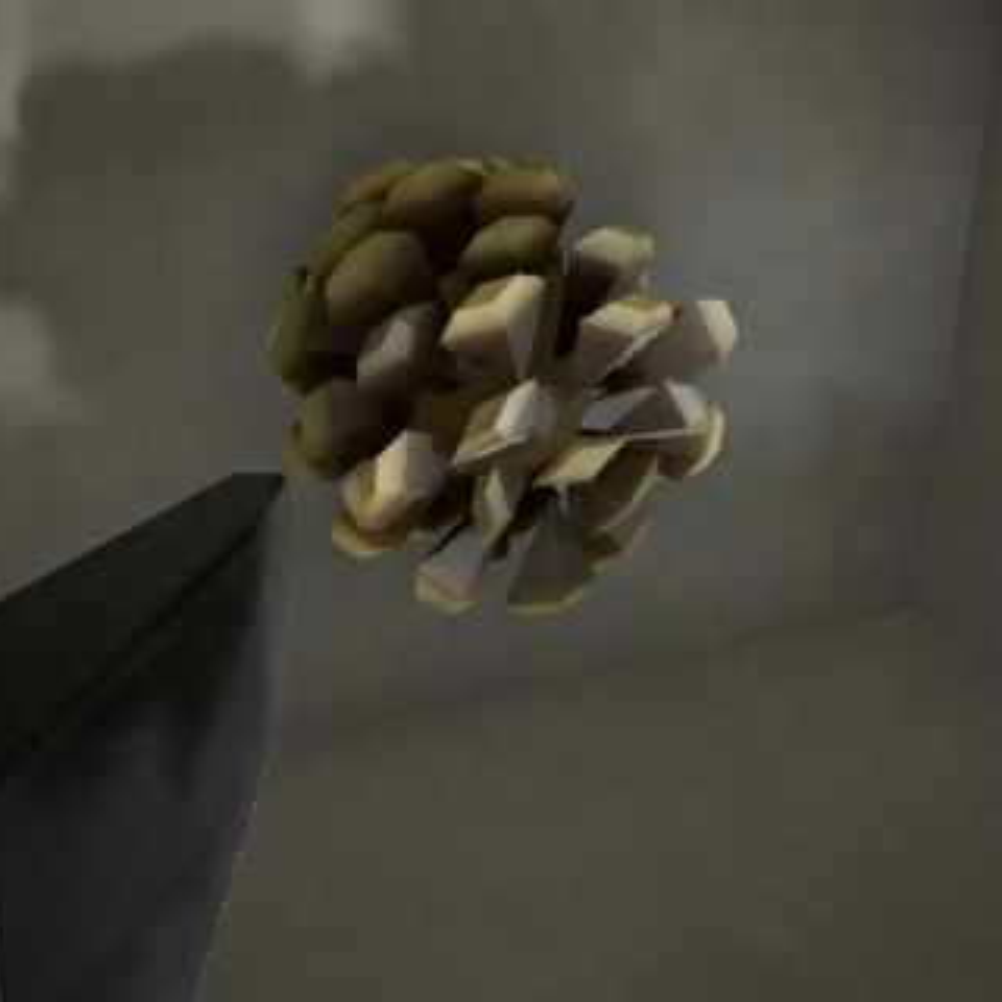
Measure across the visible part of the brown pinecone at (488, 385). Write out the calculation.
Physical size: about 4.7 cm
Opposite edges: (316, 248), (651, 515)
Size in pixels = sqrt((651 - 316)^2 + (515 - 248)^2) = 428 px
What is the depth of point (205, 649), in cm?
8.3
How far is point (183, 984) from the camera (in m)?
0.085
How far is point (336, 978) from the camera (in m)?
0.151
